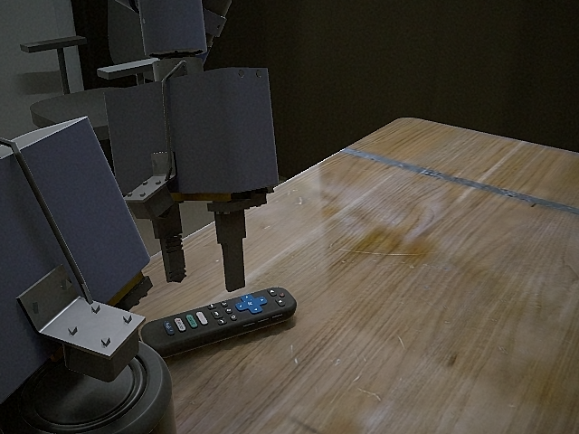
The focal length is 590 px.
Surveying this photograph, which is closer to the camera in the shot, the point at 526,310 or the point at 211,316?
the point at 211,316

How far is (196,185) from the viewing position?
1.395 ft

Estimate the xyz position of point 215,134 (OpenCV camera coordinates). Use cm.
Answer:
(-5.0, -5.6, 40.3)

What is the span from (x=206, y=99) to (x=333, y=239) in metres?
0.323

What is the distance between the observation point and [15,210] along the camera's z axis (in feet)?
0.812

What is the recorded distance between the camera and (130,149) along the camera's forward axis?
470mm

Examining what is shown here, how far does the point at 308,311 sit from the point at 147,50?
0.277 m

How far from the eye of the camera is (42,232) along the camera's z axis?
25.8 cm

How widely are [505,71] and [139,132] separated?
1.921m

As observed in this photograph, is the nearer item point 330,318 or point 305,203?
point 330,318

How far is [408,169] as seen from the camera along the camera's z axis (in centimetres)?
87.3

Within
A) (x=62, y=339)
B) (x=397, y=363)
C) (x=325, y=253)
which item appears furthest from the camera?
(x=325, y=253)

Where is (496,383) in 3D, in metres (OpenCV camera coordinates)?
(0.168, 0.136, 0.482)

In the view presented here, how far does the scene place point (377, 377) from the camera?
19.20 inches

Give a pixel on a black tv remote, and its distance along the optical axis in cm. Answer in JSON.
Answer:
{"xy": [250, 311], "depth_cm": 53.0}

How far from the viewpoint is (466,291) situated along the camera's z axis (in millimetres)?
598

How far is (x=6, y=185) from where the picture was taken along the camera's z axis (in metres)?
0.245

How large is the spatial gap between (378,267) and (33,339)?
43.9 centimetres
